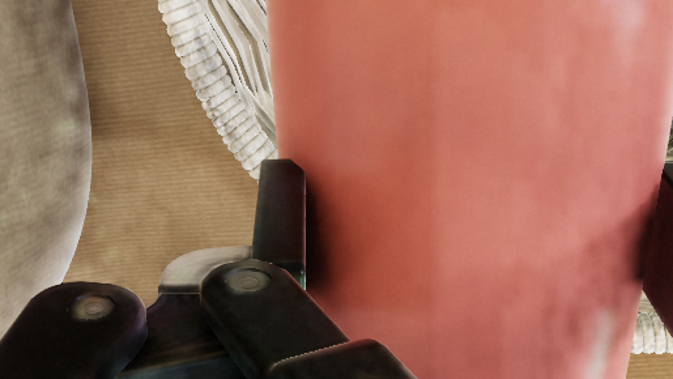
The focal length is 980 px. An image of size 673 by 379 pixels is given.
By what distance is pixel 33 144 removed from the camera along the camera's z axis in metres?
0.454

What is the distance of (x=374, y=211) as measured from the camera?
147mm

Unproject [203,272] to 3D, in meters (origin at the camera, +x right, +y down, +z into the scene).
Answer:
(-0.018, 0.011, 0.132)

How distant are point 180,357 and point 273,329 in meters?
0.013

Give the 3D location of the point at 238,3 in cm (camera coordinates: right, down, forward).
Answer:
(-3.1, -5.9, 31.1)

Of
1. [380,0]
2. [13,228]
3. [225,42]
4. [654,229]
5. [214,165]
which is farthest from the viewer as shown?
[214,165]

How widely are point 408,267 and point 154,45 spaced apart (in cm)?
43.6

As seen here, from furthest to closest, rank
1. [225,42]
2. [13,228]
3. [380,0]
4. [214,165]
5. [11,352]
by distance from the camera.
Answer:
1. [214,165]
2. [13,228]
3. [225,42]
4. [380,0]
5. [11,352]

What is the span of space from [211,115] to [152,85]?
29.3 centimetres

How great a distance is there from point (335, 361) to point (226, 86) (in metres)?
0.194

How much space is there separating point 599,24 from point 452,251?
0.125 feet

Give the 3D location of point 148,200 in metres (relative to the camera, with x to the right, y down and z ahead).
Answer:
(-0.113, 0.007, 0.590)

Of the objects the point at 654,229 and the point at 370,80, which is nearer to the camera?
the point at 370,80

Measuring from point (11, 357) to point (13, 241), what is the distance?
0.360 meters

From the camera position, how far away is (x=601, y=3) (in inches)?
5.42

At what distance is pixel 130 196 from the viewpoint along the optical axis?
0.590 meters

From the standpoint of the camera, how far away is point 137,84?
1.850 feet

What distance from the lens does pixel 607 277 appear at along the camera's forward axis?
15.2cm

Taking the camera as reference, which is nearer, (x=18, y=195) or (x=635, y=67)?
(x=635, y=67)

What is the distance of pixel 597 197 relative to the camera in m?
0.146

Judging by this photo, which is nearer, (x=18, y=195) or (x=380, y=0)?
(x=380, y=0)

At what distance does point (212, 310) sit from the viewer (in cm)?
11.6

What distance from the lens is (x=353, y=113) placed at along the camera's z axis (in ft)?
0.477
